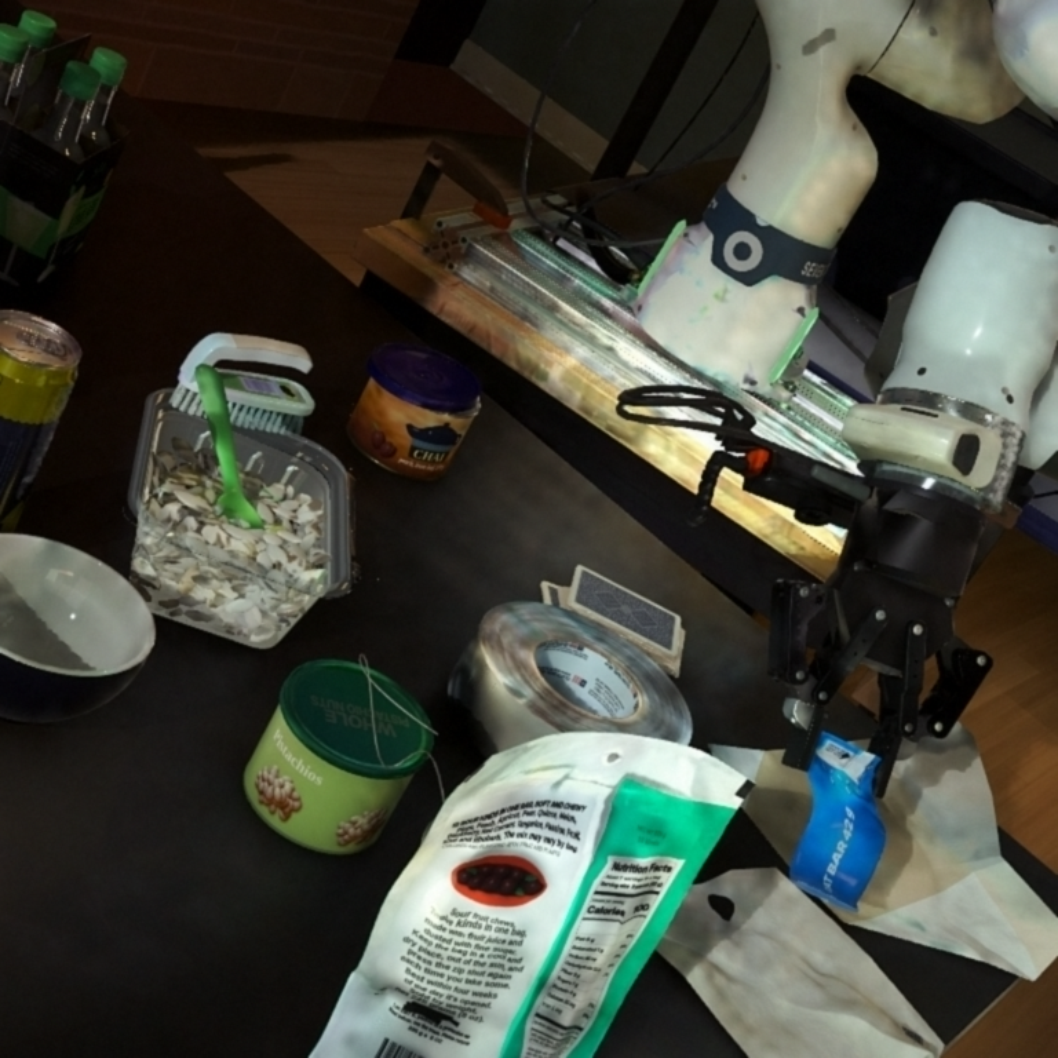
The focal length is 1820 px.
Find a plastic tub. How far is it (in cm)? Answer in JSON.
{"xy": [181, 408], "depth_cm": 118.1}
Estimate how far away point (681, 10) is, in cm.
200.8
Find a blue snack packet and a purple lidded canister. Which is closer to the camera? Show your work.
Blue snack packet: pixel (852, 843), depth ≈ 103.6 cm
Purple lidded canister: pixel (420, 380), depth ≈ 137.3 cm
Compare the depths: 103.6 < 137.3
Closer to the camera: blue snack packet
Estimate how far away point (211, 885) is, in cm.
91.5
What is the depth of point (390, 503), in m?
1.339
